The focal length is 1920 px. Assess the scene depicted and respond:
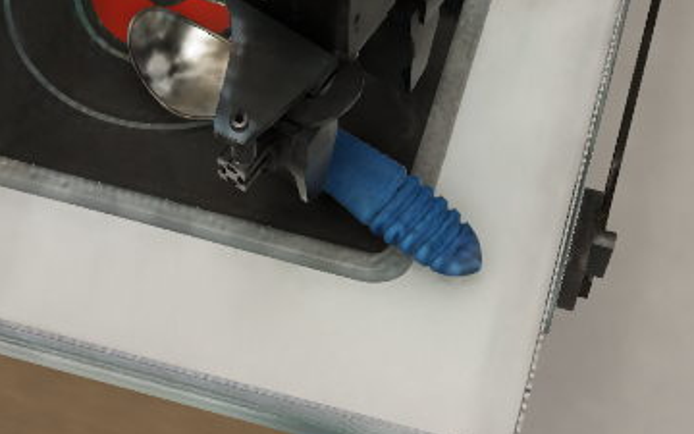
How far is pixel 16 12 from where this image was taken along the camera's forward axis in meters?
0.622

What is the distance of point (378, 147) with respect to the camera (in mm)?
602

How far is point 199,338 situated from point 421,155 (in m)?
0.091

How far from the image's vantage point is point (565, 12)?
0.631 meters

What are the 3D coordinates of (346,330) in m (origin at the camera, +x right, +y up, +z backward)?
(0.000, -0.034, -0.579)

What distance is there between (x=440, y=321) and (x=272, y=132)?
0.096 metres

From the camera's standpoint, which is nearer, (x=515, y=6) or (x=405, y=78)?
(x=405, y=78)

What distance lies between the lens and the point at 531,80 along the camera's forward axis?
0.619 metres

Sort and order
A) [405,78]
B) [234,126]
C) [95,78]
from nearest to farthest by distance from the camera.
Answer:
[234,126], [405,78], [95,78]

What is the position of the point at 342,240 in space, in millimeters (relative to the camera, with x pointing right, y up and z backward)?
(-1, -7, -588)

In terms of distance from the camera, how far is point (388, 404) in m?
0.569

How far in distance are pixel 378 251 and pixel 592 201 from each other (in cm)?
9.3

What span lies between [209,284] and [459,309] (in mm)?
77

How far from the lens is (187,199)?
1.946 ft

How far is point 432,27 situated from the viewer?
22.11 inches

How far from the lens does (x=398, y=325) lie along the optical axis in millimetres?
580

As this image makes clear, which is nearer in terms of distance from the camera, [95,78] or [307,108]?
[307,108]
